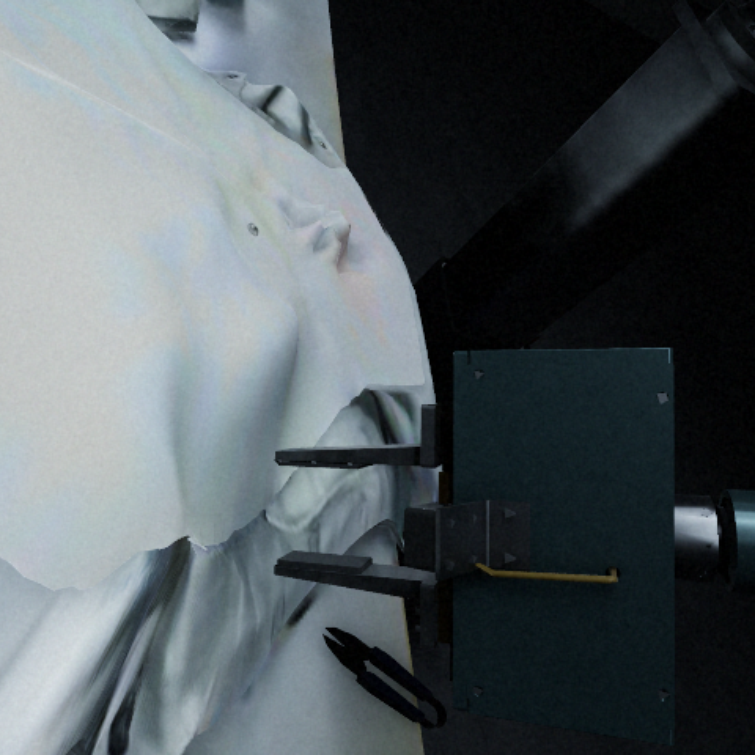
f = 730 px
### Does the thread snips located at (349, 655) fit in 18 mm of space side to side?
a: Yes
b: No
b

### Compute the depth of the white cloth located at (60, 225) in camera coordinates.
a: 84 mm
b: 173 mm
c: 355 mm
d: 41 mm
c

### How long is the thread snips located at (349, 655) at its longest point?
a: 110 mm
b: 77 mm
c: 157 mm
d: 224 mm
a

